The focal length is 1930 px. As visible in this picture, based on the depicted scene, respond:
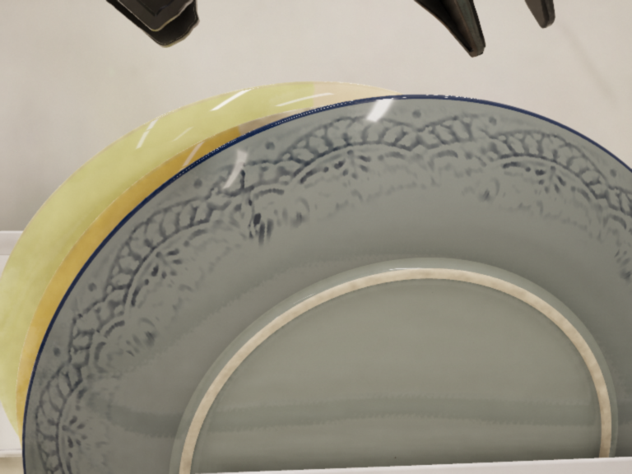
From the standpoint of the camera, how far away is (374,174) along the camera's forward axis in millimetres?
540

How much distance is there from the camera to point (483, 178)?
54.7cm

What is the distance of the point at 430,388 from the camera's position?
1.864 feet

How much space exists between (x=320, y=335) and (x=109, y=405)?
64mm

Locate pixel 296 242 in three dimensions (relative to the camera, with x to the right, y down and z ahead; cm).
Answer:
(-0.5, 0.1, 53.8)

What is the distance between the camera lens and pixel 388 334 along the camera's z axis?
555 millimetres

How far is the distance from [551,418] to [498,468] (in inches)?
1.15

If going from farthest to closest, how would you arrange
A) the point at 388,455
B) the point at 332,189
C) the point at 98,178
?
the point at 98,178 → the point at 388,455 → the point at 332,189

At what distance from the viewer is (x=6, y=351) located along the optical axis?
69.5 cm

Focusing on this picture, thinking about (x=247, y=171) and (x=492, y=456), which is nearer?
(x=247, y=171)

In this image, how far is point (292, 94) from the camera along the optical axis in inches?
26.13

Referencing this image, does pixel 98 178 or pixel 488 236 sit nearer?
pixel 488 236

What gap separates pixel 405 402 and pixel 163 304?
0.08 metres

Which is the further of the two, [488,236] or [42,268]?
[42,268]

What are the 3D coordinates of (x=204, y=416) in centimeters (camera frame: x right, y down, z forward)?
(-3.2, 5.1, 55.1)

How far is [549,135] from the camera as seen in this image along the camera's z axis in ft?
1.83

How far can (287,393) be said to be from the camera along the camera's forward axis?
21.92 inches

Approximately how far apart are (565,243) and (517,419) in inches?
2.30

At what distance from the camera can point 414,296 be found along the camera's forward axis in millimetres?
551

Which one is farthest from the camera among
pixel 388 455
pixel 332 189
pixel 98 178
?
pixel 98 178

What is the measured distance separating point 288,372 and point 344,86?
5.91 inches

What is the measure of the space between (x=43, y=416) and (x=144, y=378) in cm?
3.7

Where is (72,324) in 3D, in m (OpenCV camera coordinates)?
(-0.070, 0.025, 0.551)
